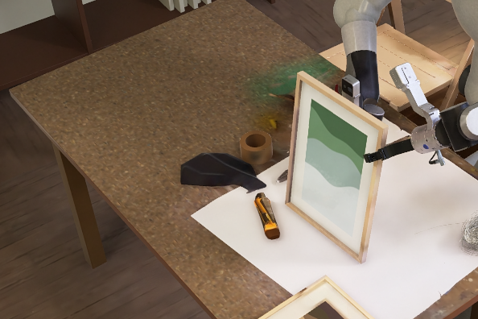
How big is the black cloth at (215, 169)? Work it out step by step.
Real span ≈ 20.3 cm
Edges: (181, 165), (255, 175)
Span in the image = √((255 − 181)² + (175 − 165)²) = 75 px
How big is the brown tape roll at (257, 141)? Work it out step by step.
Real span ≈ 9.6 cm
Edges: (256, 130), (256, 165)
Span in the image = 165 − 130 = 35 px
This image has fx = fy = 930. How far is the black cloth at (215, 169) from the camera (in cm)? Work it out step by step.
Distance from the camera = focal length × real span / span in the image = 930 × 20.3 / 75 = 251.7 cm
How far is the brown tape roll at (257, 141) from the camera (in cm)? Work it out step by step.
Distance from the camera = focal length × real span / span in the image = 930 × 9.6 / 35 = 255.1 cm
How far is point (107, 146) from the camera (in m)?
2.51
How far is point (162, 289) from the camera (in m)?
3.08
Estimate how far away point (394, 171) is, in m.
2.40
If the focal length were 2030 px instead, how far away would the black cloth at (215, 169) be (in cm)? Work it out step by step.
Distance from the camera = focal length × real span / span in the image = 2030 × 20.3 / 75 = 549.5 cm
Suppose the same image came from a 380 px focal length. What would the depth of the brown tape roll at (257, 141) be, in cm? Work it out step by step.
Distance from the camera = focal length × real span / span in the image = 380 × 9.6 / 35 = 104.2 cm
